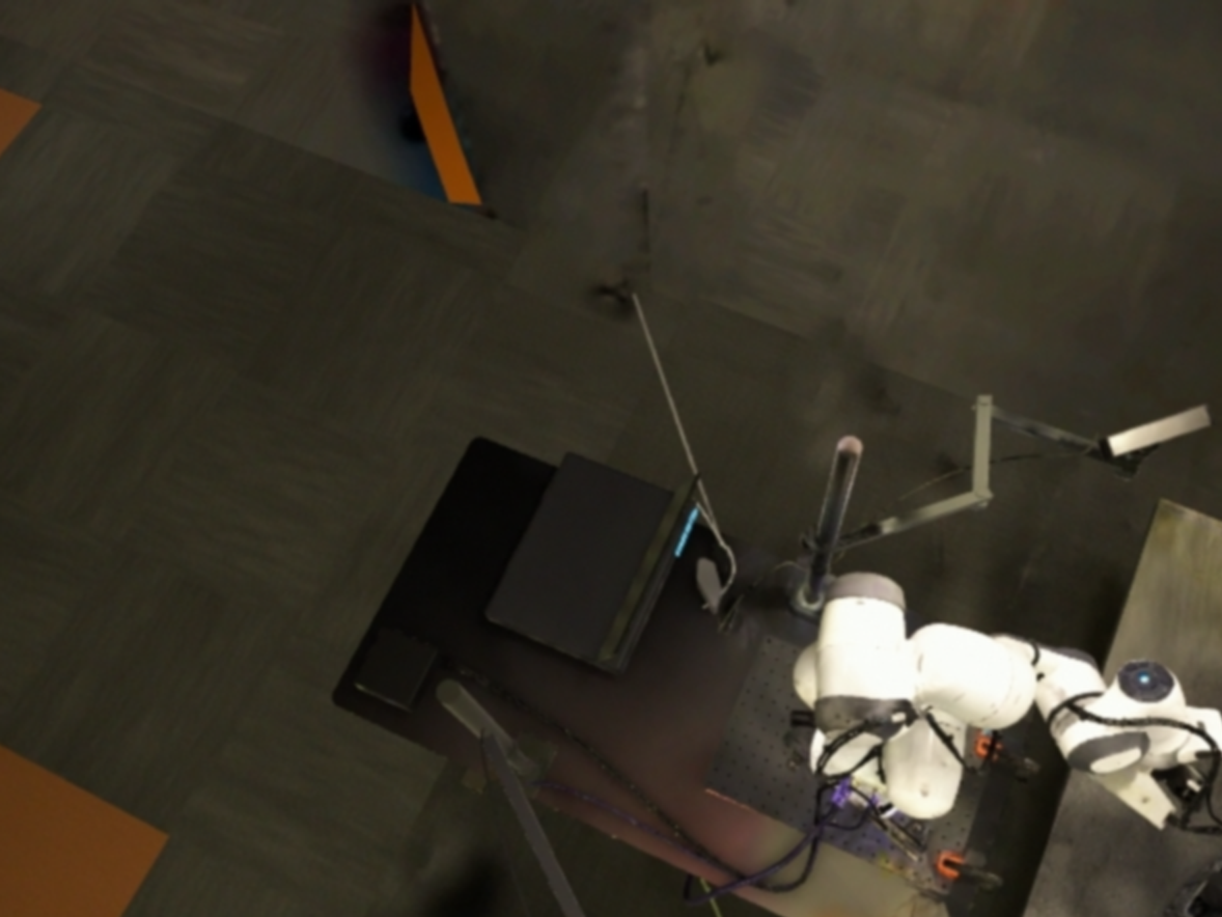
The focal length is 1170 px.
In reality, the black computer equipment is 0.28 m wide.
